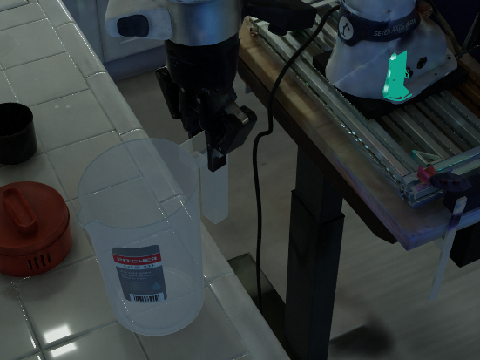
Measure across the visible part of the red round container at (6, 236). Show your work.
Actual span ≈ 13.2 cm
Edges: (16, 182), (29, 277)
Span in the image = √((29 - 16)² + (277 - 182)²) = 96 px
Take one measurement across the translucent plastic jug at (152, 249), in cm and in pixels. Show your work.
Actual span ≈ 23.0 cm
Edges: (152, 137), (152, 336)
Span in the image = 336 - 137 = 199 px
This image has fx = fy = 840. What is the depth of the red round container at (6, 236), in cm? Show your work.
Distance from the camera = focal length × actual span / span in the image = 840 × 13.2 / 96 = 115.5 cm
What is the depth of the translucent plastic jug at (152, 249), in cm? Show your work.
Distance from the camera = focal length × actual span / span in the image = 840 × 23.0 / 199 = 97.1 cm
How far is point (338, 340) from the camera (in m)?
2.096
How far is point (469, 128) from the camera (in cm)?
133.3
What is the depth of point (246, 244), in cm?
231.9
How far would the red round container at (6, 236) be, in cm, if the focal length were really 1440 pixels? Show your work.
Distance from the camera = focal length × actual span / span in the image = 1440 × 13.2 / 96 = 198.0 cm
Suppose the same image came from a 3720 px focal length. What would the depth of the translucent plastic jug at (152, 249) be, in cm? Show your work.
Distance from the camera = focal length × actual span / span in the image = 3720 × 23.0 / 199 = 429.9 cm
